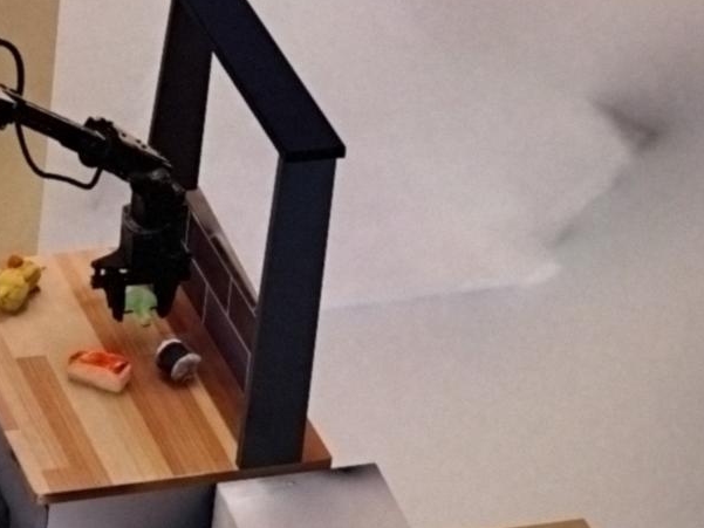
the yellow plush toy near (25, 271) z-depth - 4.52 m.
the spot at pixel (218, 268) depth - 4.48 m.
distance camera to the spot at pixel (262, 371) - 4.28 m.
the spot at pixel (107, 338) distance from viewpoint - 4.50 m.
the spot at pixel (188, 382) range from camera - 4.45 m.
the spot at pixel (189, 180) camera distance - 4.55 m.
